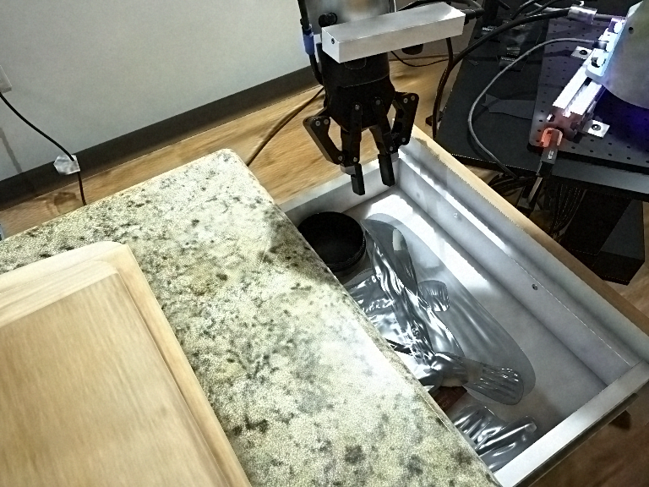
How do the surface at (272, 420) and the cord at pixel (470, 128) compare, which is closer to the camera?
surface at (272, 420)
How do the surface at (591, 281) and the surface at (577, 467) compare, which is closer to the camera?
surface at (591, 281)
How do the surface at (220, 349) and the surface at (77, 53) compare, which is closer to the camera?
surface at (220, 349)
How do the surface at (111, 396) and the surface at (277, 90) compare, which is closer to the camera?
surface at (111, 396)
